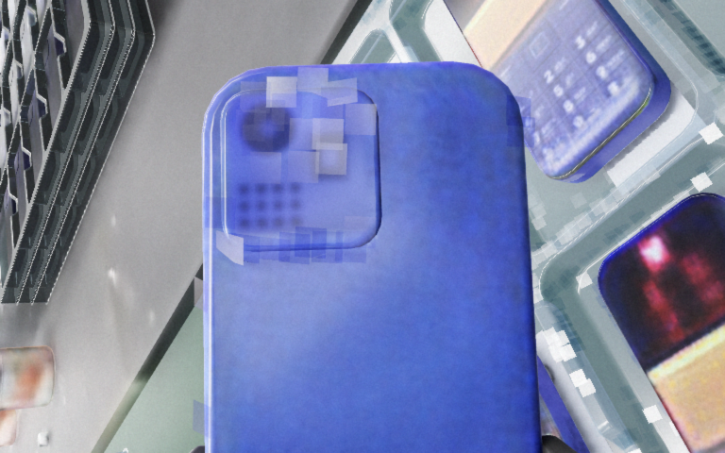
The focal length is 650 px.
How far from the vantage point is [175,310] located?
0.53 metres

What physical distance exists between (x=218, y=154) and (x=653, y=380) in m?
0.17

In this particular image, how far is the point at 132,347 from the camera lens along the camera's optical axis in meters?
0.60

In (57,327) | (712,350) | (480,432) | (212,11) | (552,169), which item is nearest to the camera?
(480,432)

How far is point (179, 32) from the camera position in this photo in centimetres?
55.2

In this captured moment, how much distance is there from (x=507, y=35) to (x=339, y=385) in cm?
20.0

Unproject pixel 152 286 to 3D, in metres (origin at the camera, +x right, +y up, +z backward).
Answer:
(-0.184, -0.053, -0.571)

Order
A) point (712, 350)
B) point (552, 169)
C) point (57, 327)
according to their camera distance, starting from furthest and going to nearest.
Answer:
point (57, 327), point (552, 169), point (712, 350)

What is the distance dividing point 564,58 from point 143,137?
466 millimetres

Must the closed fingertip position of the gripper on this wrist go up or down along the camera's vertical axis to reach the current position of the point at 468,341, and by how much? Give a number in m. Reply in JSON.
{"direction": "up", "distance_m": 0.023}

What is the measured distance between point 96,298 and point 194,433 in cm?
25.5

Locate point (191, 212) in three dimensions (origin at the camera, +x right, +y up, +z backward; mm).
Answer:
(-134, 11, -512)

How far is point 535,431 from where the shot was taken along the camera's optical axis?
99mm

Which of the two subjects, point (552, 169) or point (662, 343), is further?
point (552, 169)

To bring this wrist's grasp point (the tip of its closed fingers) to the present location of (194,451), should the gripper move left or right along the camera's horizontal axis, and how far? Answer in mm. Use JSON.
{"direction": "left", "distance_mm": 28}

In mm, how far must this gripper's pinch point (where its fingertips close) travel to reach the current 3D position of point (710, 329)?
133

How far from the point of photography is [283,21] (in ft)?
1.35

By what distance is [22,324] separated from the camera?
1.02 metres

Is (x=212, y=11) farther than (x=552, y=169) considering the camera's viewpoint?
Yes

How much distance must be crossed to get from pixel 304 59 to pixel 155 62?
0.26 meters

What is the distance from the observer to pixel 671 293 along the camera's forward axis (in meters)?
0.20

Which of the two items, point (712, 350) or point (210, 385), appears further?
point (712, 350)

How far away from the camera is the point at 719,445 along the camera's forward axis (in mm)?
188

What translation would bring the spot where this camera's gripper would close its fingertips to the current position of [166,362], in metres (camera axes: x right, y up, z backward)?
(-0.175, -0.080, -0.468)

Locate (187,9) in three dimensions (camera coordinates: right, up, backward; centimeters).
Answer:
(-14.5, 18.0, -54.1)

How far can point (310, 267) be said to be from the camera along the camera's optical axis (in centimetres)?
10.1
